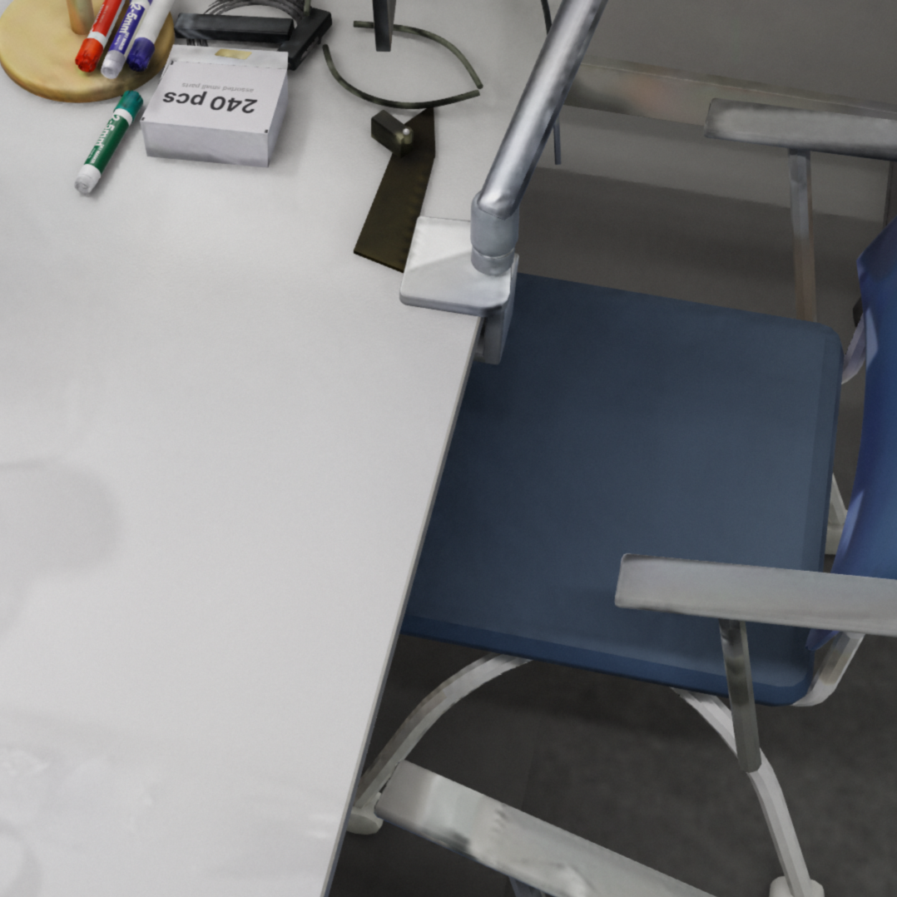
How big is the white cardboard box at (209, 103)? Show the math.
Physical size ≈ 12.2 cm
Endpoints: (151, 98), (286, 110)
Apparent size = √((286 − 151)² + (110 − 98)²) = 136 px
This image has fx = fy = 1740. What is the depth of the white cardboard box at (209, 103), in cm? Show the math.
Depth = focal length × physical size ÷ apparent size = 1740 × 12.2 ÷ 136 = 156.1 cm
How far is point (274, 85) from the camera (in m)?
1.56
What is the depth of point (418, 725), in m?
1.81
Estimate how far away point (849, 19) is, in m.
2.30
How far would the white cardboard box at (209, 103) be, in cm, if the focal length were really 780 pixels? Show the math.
Depth = focal length × physical size ÷ apparent size = 780 × 12.2 ÷ 136 = 70.0 cm
